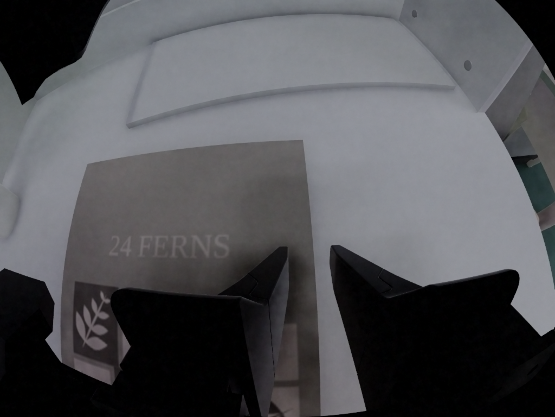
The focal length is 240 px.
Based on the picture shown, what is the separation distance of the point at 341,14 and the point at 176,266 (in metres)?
0.397

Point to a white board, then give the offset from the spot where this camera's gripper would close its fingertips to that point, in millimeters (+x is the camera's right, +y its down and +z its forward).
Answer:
(274, 49), offset (-18, -207, 131)

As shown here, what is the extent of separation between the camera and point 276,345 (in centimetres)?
7.2

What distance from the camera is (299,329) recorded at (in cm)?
11.1

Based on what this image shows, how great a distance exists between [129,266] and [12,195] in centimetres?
26.3

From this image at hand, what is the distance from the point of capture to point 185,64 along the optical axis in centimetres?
24.0

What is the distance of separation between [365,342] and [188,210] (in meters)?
0.115

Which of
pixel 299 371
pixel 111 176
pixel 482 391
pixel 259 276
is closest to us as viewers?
pixel 482 391

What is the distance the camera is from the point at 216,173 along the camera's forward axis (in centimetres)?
14.6

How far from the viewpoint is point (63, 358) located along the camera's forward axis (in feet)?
0.326

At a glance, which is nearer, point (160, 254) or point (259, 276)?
point (259, 276)

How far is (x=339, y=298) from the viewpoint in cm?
9.2

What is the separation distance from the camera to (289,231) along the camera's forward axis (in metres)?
0.131

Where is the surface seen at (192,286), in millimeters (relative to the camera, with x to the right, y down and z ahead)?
(-45, 41, 121)

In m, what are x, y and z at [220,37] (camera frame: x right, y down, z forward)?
(-0.074, -0.223, 0.261)

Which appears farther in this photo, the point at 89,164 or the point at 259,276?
the point at 89,164

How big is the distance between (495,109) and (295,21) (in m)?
0.572

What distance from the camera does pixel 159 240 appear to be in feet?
0.429
